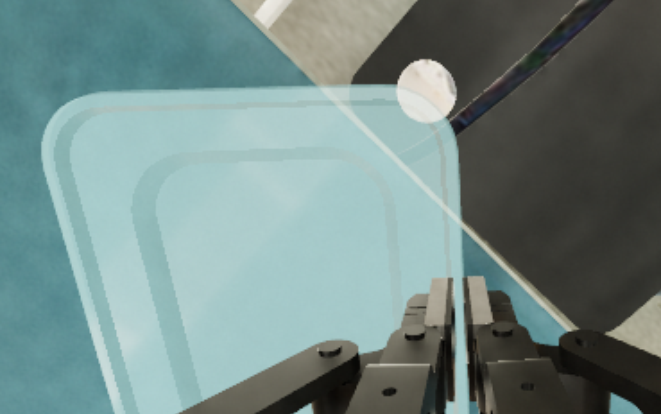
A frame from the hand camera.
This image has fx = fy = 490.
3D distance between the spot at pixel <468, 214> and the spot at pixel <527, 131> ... 14.8 centimetres
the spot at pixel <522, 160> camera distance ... 68.0 centimetres
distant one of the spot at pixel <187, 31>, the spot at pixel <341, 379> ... the spot at pixel <187, 31>
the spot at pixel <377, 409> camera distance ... 7.7 centimetres
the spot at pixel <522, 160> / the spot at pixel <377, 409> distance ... 67.2 centimetres
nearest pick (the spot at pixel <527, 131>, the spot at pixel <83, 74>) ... the spot at pixel <83, 74>
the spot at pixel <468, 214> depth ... 71.7 centimetres
